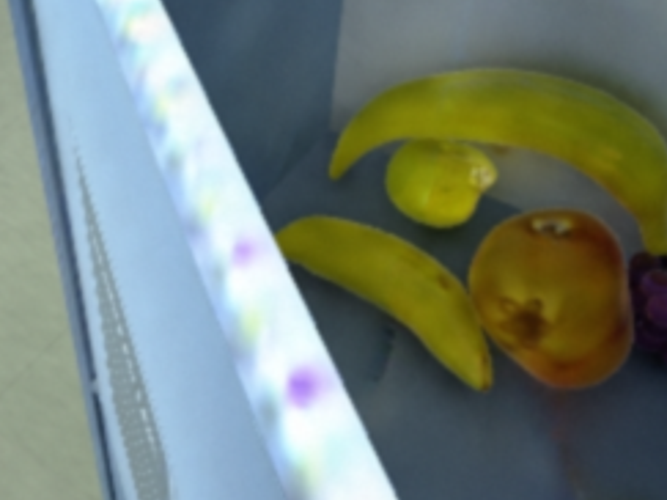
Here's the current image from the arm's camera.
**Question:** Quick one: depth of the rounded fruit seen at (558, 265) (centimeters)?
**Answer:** 41.9

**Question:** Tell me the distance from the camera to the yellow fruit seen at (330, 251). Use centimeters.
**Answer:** 47.8

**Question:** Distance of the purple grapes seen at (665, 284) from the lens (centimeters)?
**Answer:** 45.9

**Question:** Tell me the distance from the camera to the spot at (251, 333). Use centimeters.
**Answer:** 8.8

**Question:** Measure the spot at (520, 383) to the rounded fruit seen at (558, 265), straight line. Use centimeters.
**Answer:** 7.8

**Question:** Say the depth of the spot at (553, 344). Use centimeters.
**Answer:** 42.7

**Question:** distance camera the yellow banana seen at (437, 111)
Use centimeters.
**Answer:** 48.9

